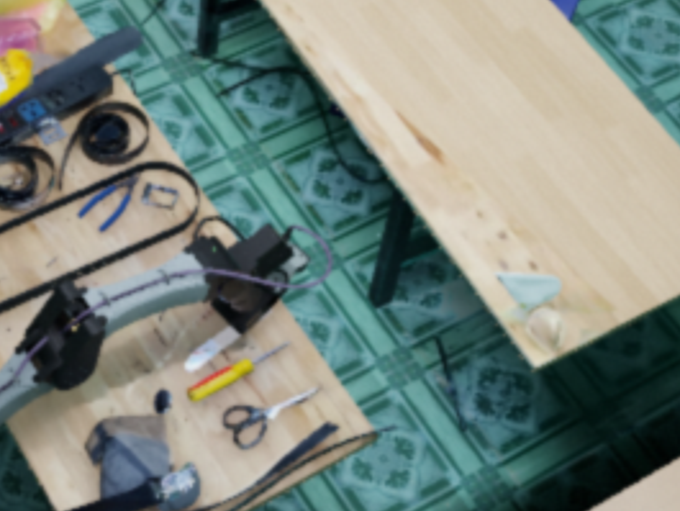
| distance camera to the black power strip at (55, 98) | 2.46 meters |
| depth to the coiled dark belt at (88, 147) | 2.42 meters |
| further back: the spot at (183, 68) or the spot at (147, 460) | The spot at (183, 68) |
